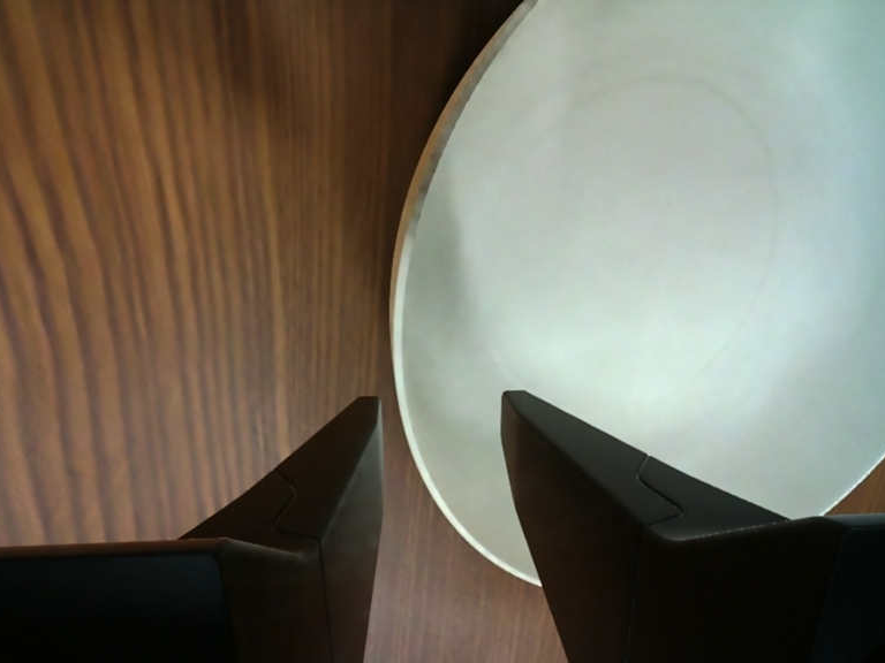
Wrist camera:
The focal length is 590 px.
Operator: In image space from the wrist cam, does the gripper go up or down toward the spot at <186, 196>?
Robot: up
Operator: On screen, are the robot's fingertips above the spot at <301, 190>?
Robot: no
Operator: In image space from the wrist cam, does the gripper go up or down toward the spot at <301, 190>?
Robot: up
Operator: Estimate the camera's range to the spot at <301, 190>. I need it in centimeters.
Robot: approximately 16.6 centimetres
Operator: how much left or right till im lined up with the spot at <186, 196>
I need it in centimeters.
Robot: 6.4 centimetres to the left
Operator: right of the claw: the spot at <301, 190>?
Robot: no
